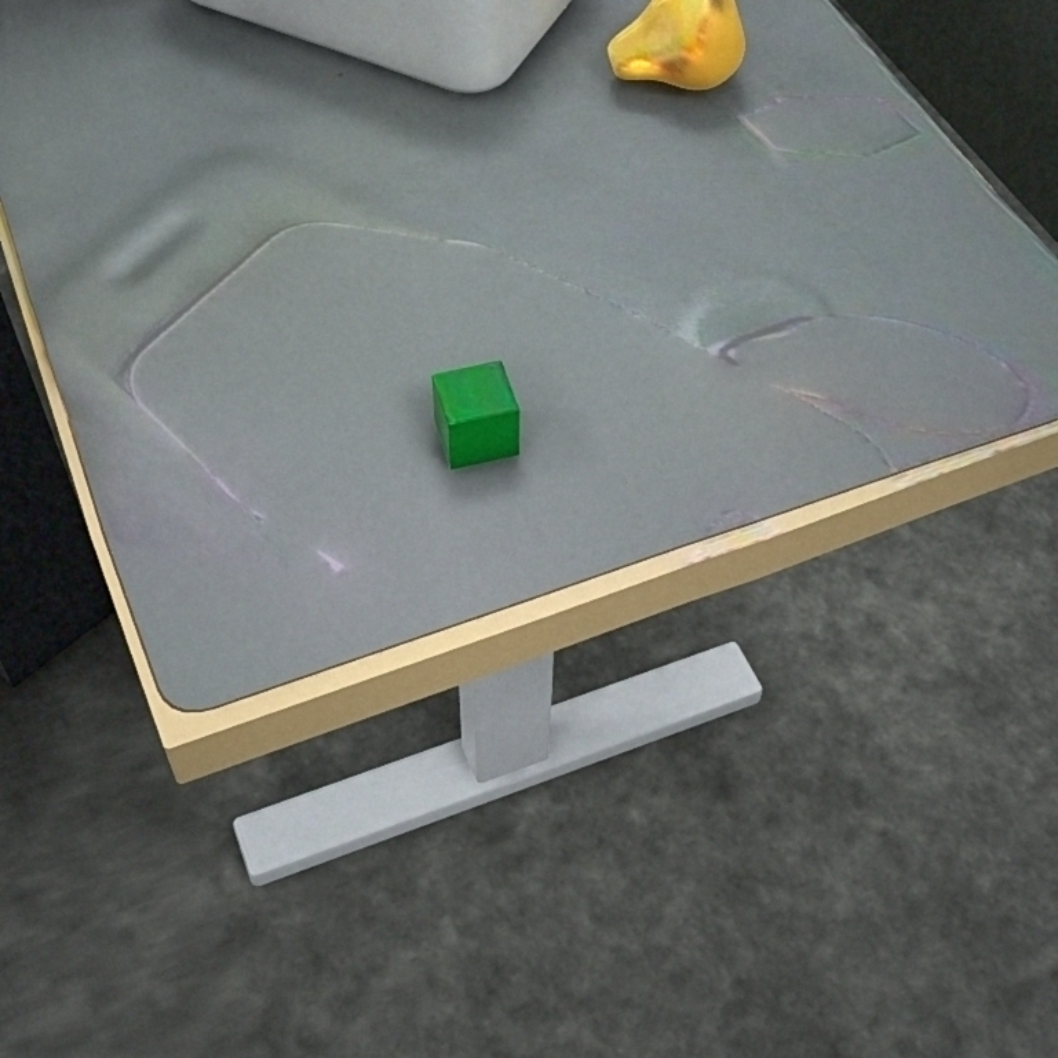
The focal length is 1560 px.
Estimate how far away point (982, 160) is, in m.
2.210
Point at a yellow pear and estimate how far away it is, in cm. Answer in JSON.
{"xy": [677, 26], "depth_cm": 104.2}
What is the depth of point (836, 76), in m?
1.108
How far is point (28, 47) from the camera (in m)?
1.117
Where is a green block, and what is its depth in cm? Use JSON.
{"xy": [464, 401], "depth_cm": 87.3}
